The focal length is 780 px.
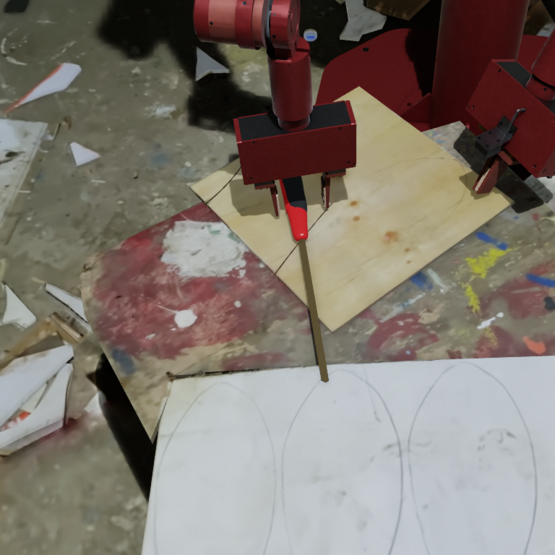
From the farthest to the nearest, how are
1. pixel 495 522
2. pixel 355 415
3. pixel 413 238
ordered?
pixel 413 238 → pixel 355 415 → pixel 495 522

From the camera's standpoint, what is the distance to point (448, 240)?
3.285ft

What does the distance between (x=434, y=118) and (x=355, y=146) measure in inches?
18.72

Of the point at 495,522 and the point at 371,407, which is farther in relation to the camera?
the point at 371,407

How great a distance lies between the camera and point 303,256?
989 millimetres

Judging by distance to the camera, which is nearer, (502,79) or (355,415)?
(355,415)

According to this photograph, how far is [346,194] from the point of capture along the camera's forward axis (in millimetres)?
1061

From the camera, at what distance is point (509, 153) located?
96.0cm

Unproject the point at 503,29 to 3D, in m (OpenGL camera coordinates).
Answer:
(0.338, 0.371, -1.164)

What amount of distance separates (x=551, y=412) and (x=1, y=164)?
140.3 cm

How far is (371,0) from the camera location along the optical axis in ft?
6.648

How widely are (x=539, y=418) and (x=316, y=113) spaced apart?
0.427 meters

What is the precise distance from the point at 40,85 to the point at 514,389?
1507 mm

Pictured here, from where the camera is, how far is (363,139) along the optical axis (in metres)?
1.120

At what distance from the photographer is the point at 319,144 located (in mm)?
927

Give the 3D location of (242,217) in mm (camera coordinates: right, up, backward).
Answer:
(-47, 82, -1051)

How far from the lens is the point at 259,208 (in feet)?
3.471
